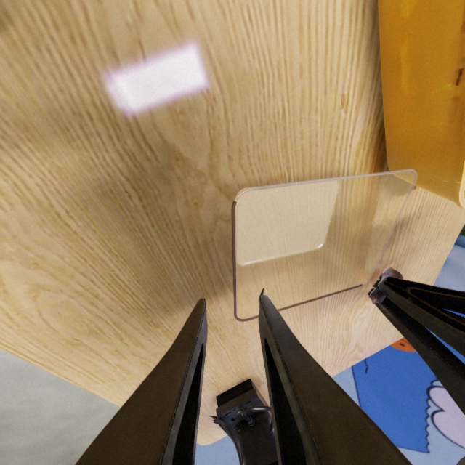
Please say if the clear rectangular slab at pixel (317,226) is on the left or right of the tool. Reply in plain English. Measured against the claw, the clear rectangular slab lies right.
To center the gripper on the spot at pixel (410,58), go left or right? Reply in plain English. To center on the spot at pixel (410,58), the arm must translate right.
Camera distance of the clear rectangular slab? Reply in plain English. From the viewpoint of this photo, the clear rectangular slab is 19cm away.
